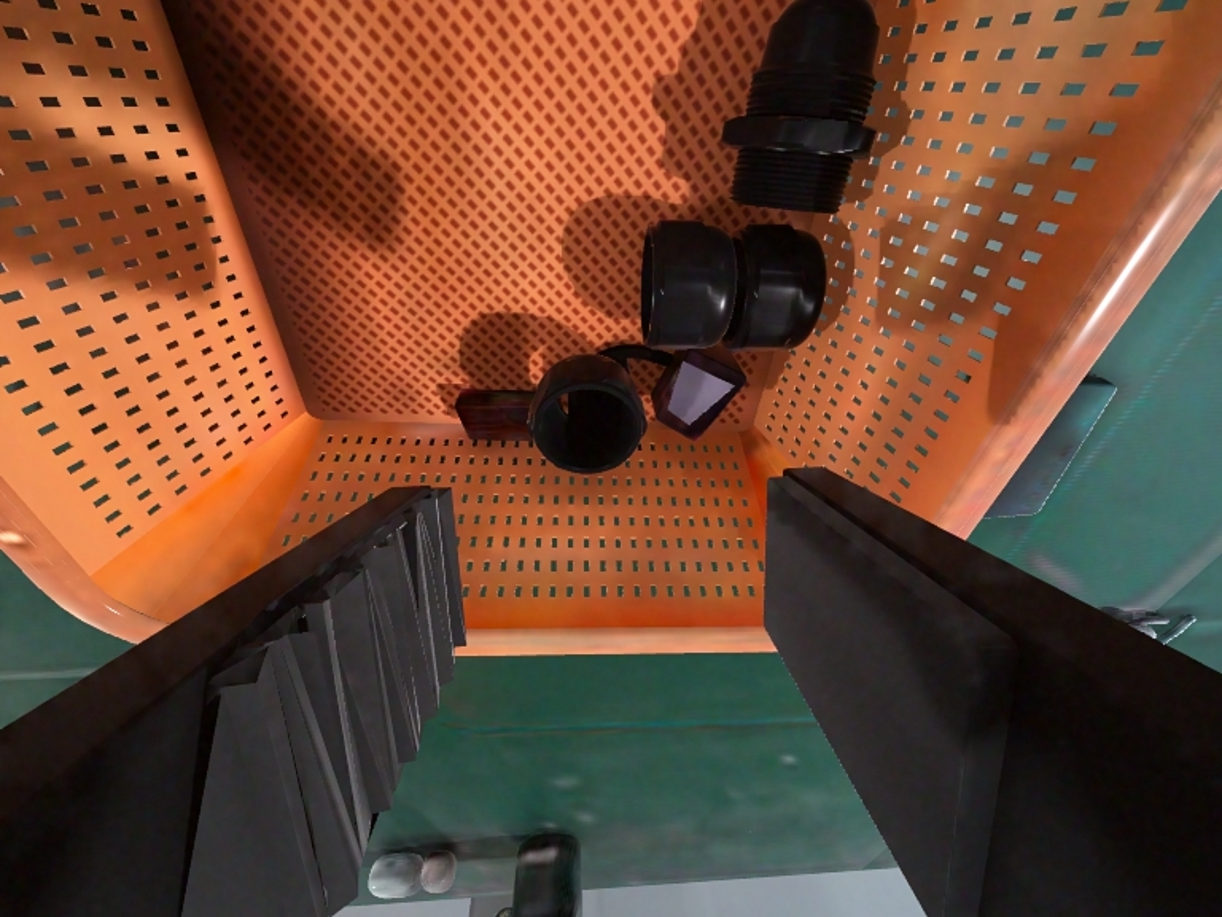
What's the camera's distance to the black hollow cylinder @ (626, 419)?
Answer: 18.6 cm
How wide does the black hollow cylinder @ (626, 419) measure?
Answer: 4.1 cm
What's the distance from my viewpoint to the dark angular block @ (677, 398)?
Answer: 18.4 cm
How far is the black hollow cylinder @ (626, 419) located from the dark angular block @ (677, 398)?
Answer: 2.1 cm
